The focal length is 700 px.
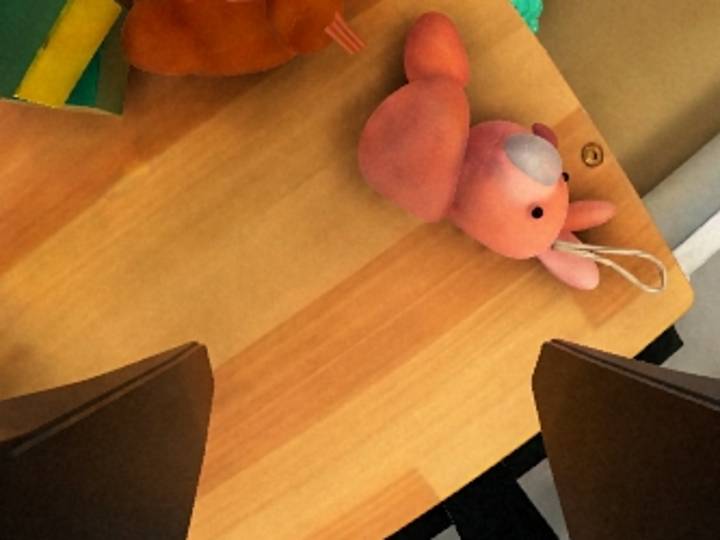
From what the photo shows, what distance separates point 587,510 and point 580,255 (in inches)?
4.32

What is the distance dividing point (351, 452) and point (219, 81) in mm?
117

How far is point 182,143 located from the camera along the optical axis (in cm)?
19.0

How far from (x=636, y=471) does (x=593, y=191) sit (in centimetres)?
14.0

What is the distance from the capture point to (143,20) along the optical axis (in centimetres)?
15.1

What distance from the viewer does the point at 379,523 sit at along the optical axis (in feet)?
0.694

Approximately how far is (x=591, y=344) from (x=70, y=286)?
0.159 m

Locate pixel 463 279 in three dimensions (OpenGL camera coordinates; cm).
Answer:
(3.0, -0.3, -20.3)

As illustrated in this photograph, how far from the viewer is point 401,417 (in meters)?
0.207

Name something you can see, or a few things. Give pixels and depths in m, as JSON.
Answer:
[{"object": "coral pink toy", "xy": [435, 156], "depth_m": 0.157}]

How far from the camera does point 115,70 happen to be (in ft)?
0.562

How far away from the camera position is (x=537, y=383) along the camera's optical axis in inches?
4.57

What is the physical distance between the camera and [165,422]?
3.40 inches

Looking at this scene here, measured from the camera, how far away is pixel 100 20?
146 millimetres

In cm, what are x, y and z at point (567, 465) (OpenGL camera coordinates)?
(3.1, -3.0, -10.0)
